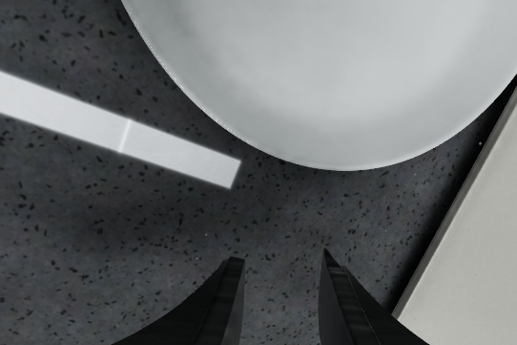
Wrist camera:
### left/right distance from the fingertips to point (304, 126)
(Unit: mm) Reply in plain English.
Best guess: 9 mm to the right.

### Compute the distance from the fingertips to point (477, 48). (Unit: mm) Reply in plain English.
Around 143 mm, I'd say.

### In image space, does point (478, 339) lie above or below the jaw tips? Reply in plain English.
Point (478, 339) appears below the jaw tips in the shot.

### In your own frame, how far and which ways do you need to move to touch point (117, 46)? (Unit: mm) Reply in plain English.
You'd move 61 mm to the left, 78 mm up and 36 mm forward.

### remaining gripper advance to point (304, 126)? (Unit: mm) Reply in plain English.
Approximately 51 mm.

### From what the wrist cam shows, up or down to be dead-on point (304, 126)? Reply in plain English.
Head up to aim at point (304, 126).

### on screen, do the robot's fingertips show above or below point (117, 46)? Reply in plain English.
The robot's fingertips appear below point (117, 46) in the image.

